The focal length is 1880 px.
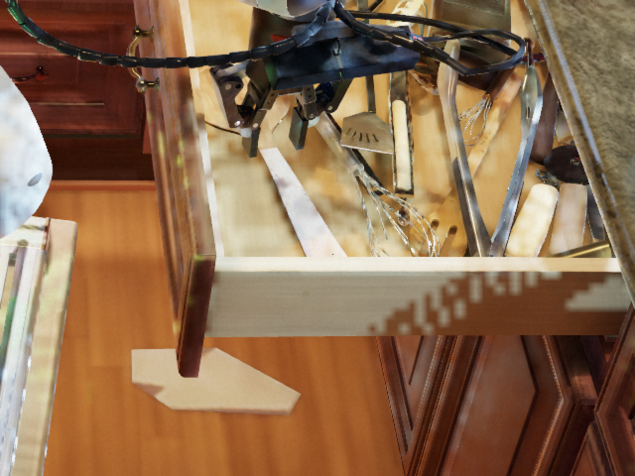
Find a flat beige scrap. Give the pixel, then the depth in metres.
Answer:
[246, 386], 2.586 metres

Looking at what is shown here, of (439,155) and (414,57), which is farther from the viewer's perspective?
(439,155)

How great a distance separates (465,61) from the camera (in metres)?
1.910

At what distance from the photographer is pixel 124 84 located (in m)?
2.666

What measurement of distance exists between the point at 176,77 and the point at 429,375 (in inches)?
26.58

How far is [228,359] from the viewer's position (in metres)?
2.616

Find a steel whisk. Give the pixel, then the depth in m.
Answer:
(335, 146), 1.787 m

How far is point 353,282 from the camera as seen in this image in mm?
1618

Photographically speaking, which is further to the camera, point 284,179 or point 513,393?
point 513,393

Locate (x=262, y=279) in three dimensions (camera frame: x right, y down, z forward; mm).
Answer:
(-47, 35, 1598)

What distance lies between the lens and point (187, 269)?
157.5 cm

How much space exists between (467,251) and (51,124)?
1106 millimetres

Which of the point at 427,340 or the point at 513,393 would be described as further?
the point at 427,340

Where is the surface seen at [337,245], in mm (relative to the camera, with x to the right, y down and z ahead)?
(19, 7, 1717)

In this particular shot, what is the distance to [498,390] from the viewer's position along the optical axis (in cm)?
196.8

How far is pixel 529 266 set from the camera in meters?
1.645

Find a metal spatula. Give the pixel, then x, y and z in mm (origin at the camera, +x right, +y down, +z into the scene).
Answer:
(365, 121), at (47, -114, 1830)

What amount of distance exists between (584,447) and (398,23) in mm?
490

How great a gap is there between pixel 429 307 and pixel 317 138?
250 mm

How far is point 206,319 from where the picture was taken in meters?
1.598
